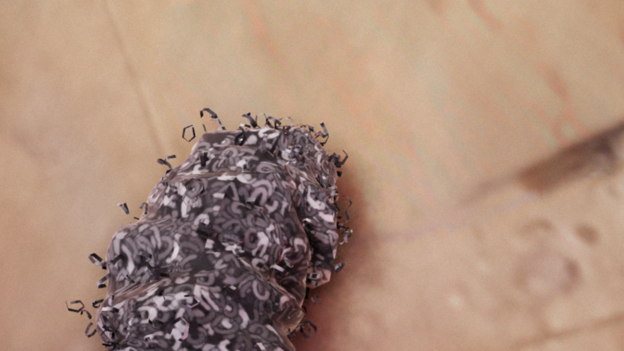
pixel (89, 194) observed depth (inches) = 14.7
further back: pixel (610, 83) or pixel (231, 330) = pixel (610, 83)
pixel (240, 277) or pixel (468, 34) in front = pixel (240, 277)
